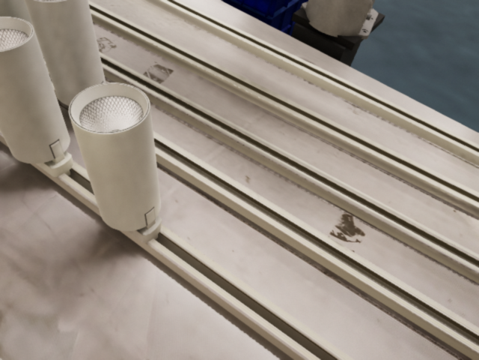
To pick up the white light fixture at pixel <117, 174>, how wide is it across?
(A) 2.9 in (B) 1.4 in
(A)
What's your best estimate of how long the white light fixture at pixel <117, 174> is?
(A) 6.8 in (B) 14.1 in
(A)
